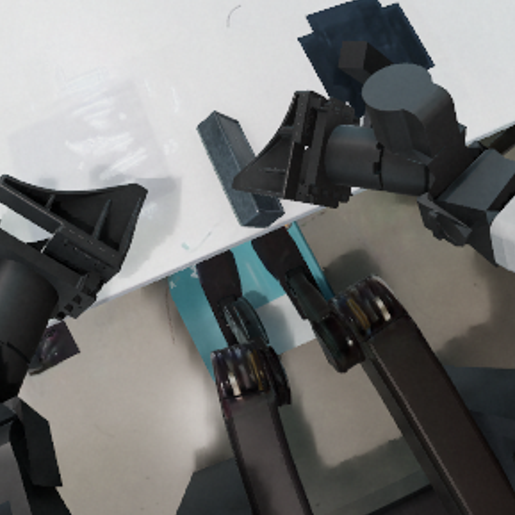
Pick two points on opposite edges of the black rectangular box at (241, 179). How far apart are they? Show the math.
Actual span ≈ 13.5 cm
Opposite edges: (208, 114), (266, 227)
Span in the image = √((266 - 208)² + (227 - 114)²) = 127 px
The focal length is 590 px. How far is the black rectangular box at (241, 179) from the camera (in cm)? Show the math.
Depth = focal length · actual span / span in the image = 590 · 13.5 / 127 = 62.7 cm
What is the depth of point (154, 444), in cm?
125.5
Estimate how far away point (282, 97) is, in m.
0.681
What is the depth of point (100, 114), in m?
0.653
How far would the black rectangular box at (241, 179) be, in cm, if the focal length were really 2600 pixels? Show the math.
Depth = focal length · actual span / span in the image = 2600 · 13.5 / 127 = 276.4 cm
